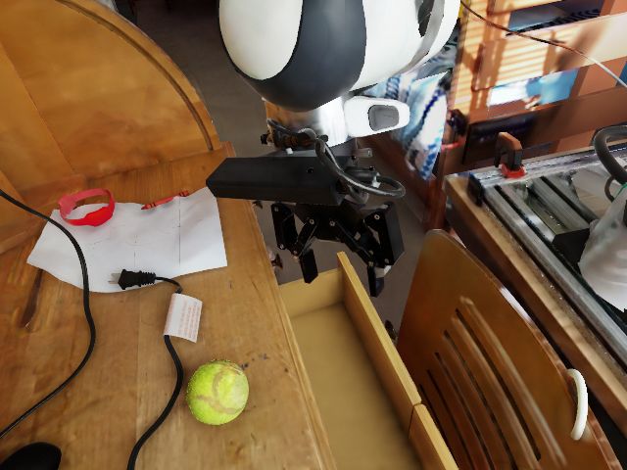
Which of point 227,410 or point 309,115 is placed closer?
point 309,115

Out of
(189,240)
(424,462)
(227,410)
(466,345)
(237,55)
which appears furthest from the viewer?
(189,240)

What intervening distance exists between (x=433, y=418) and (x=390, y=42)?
0.558m

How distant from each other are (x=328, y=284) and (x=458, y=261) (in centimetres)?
20.7

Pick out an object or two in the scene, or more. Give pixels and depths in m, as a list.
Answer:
- green tennis ball (209, 385): 0.390 m
- red band (99, 215): 0.650 m
- black power cable (183, 324): 0.493 m
- curved tube (581, 386): 0.348 m

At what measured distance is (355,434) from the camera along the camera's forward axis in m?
0.527

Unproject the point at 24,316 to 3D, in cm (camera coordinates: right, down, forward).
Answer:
(-39.5, 11.2, 54.5)

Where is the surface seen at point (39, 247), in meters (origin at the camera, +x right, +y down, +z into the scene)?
(-0.401, 0.018, 0.584)

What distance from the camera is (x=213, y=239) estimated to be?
61.5 centimetres

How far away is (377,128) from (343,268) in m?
0.292

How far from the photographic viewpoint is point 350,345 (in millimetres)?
621

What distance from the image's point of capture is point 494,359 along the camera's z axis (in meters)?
0.466

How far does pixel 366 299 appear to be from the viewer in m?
0.564

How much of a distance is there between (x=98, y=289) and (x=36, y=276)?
111 millimetres

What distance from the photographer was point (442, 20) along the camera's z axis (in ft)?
0.892

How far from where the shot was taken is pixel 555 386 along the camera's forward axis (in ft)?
1.234

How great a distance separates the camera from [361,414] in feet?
1.785

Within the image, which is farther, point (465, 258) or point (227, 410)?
point (465, 258)
